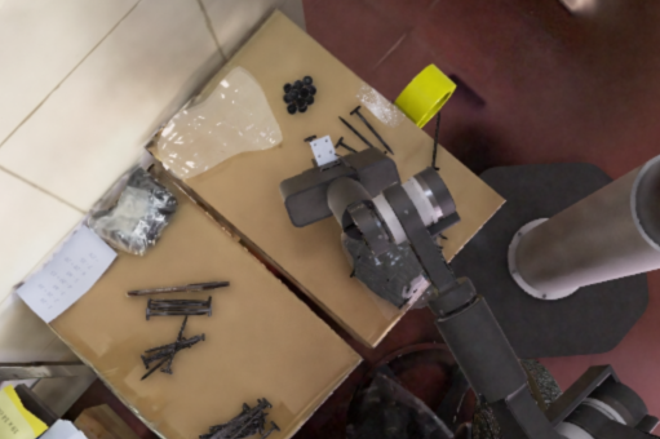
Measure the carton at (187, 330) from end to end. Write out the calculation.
Actual size: about 37.4 cm
Opposite edges: (113, 260), (296, 432)
Size in the image = sqrt((296 - 113)^2 + (432 - 260)^2) = 251 px
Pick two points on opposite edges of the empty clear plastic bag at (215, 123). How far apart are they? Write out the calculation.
Actual size: about 17.6 cm
Opposite edges: (157, 150), (267, 101)
Size in the image = sqrt((267 - 157)^2 + (150 - 101)^2) = 120 px
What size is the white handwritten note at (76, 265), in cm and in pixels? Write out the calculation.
Actual size: about 14.2 cm
Opposite edges: (32, 309), (103, 240)
Size in the image = sqrt((103 - 32)^2 + (309 - 240)^2) = 99 px
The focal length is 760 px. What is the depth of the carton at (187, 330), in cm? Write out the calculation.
Distance = focal length * actual size / size in the image = 760 * 37.4 / 251 = 113.2 cm
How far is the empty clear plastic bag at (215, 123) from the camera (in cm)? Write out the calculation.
Distance = focal length * actual size / size in the image = 760 * 17.6 / 120 = 111.5 cm
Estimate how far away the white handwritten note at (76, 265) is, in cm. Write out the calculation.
Distance = focal length * actual size / size in the image = 760 * 14.2 / 99 = 109.0 cm
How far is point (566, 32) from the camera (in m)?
2.121
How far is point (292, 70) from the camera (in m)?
1.136
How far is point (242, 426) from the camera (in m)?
1.103
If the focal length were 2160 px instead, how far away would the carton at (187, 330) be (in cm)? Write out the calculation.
Distance = focal length * actual size / size in the image = 2160 * 37.4 / 251 = 321.8 cm
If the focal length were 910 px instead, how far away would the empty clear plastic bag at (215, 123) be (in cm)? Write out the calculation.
Distance = focal length * actual size / size in the image = 910 * 17.6 / 120 = 133.5 cm
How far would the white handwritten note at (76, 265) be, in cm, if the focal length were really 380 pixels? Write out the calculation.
Distance = focal length * actual size / size in the image = 380 * 14.2 / 99 = 54.5 cm
